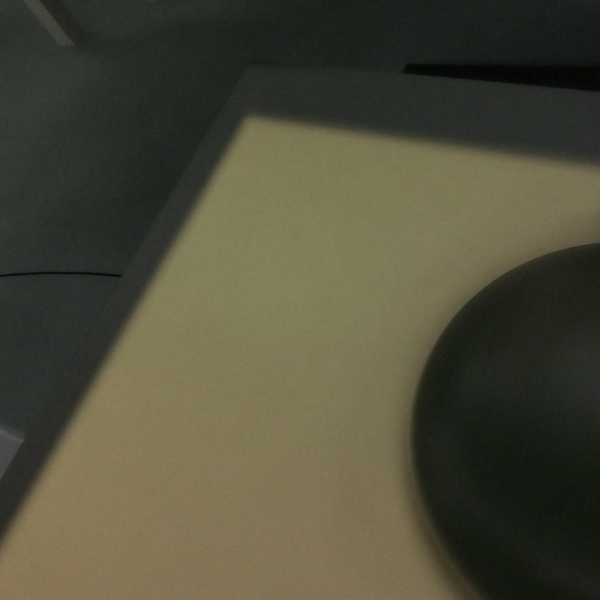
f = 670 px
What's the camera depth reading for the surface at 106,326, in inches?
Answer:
Estimated at 8.0 inches.
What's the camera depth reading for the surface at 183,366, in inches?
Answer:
Estimated at 7.4 inches.
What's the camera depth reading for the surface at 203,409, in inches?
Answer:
Estimated at 7.1 inches.
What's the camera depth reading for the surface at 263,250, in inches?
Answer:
Estimated at 7.8 inches.
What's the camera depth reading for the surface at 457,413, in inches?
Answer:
Estimated at 5.2 inches.
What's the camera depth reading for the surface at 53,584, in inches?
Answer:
Estimated at 6.7 inches.
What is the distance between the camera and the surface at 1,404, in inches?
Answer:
It's roughly 44.2 inches from the lens.
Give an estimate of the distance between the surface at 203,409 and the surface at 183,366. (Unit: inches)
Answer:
That's roughly 0.6 inches.
